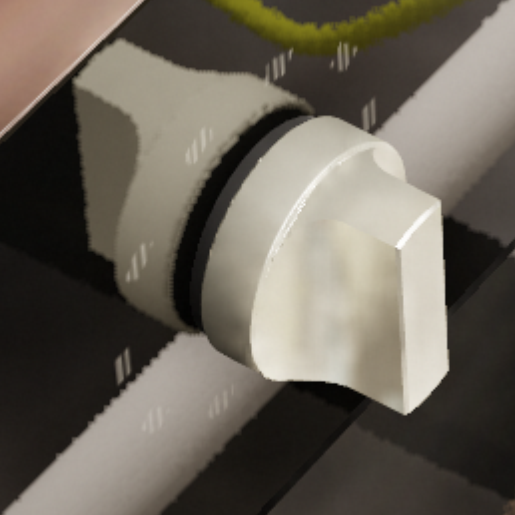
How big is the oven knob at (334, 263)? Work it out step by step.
Physical size ≈ 3.8 cm
Opposite edges: (303, 380), (369, 133)
Apparent size = √((369 - 303)² + (380 - 133)²) = 256 px
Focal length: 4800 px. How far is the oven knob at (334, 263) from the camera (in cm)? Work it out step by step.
Depth = focal length × physical size / apparent size = 4800 × 3.8 / 256 = 71.2 cm
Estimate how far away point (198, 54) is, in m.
0.648
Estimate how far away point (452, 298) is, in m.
0.752
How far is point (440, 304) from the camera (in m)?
0.677
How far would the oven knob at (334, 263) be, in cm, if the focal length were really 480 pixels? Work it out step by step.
Depth = focal length × physical size / apparent size = 480 × 3.8 / 256 = 7.1 cm
